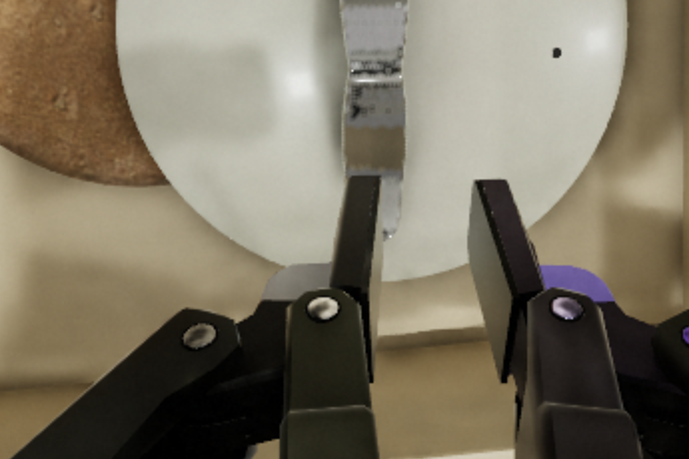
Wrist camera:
Query: My fingers vs pixel (276, 110): how far apart, left to right in cm? Use signs: + is right.
Result: -5.3
Query: By how much should the gripper move forward to bring its tips level with pixel (276, 110) in cm?
Result: 11.3
Query: Distance from the jaw tips to pixel (194, 38) along the approach axis in cm?
Result: 12.0
Query: Does aligning the hand with pixel (194, 38) involve moving right? Reply YES or NO.
Result: NO
